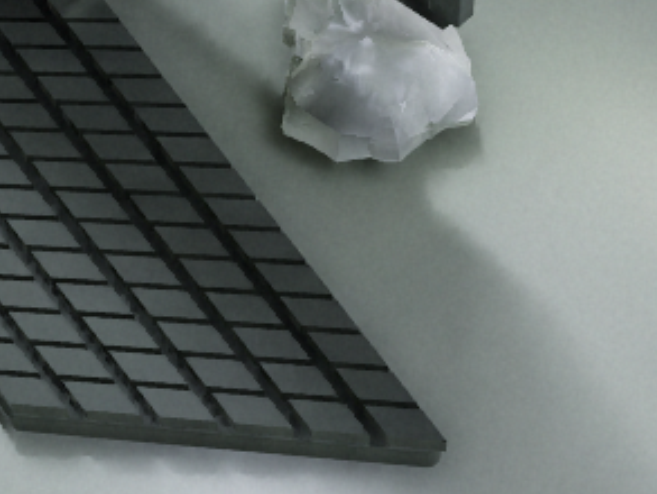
Q: What's farther from the viewpoint: point (214, 10) or point (66, 299)? Tell me briefly.
A: For point (214, 10) versus point (66, 299), the deeper object is point (214, 10).
Q: Depth of the crumpled wrapper near (346, 57) from the viewer? Tell me briefly.
A: The range from the camera to the crumpled wrapper near (346, 57) is 62.6 cm.
Q: How far apart are the crumpled wrapper near (346, 57) and point (66, 299) in real space, point to point? Tell me briefly.
A: A straight line from the crumpled wrapper near (346, 57) to point (66, 299) would be 14.9 cm long.
